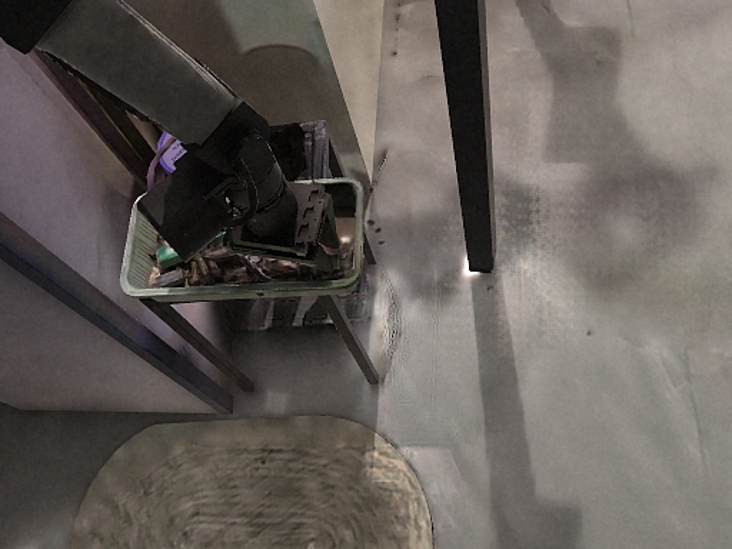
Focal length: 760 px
Q: Tell me the distance from the camera to the spot at (283, 206).
A: Looks like 736 mm.
Q: Range to the spot at (348, 76)?
A: Roughly 1202 mm from the viewpoint.
Q: the depth at the spot at (325, 259)?
A: It's about 813 mm away.
Q: Compared with the spot at (188, 489), is the spot at (123, 343) farther from the camera?
A: No
Q: How far is it from the spot at (283, 206) over to the spot at (188, 489)?
A: They're about 674 mm apart.
